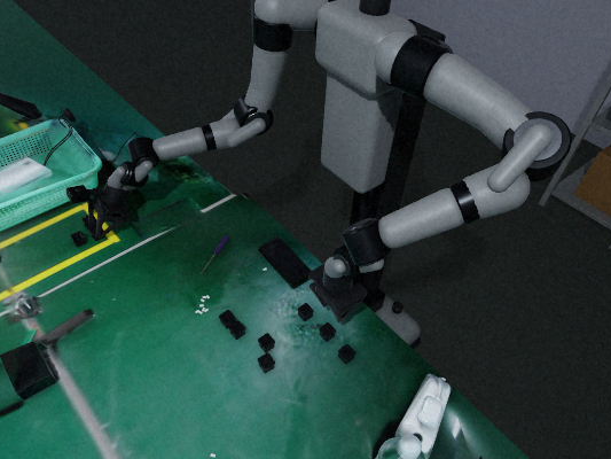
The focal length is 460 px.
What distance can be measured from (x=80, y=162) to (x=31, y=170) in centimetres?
13.3

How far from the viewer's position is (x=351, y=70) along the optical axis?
35.84 inches

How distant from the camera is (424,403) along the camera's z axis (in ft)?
2.928

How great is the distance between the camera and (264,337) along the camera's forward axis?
1.003m

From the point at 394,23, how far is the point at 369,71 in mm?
96

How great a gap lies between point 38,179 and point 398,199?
1.054 m

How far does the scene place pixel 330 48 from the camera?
931 mm

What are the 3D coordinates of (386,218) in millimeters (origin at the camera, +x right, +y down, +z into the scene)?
(126, -17, 705)

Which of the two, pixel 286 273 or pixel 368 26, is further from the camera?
pixel 286 273

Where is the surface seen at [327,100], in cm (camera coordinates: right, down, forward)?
(5.1, -29.9, 106.3)

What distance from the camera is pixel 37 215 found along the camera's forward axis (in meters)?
1.255

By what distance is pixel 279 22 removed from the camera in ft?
3.115

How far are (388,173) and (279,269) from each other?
0.382 m

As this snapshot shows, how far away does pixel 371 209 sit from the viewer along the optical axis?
1.305 metres

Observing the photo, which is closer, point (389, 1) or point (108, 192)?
point (389, 1)

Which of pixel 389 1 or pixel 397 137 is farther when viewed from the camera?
pixel 397 137

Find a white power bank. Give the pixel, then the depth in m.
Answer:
(6, 178), 1.329 m

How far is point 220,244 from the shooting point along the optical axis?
1193 mm
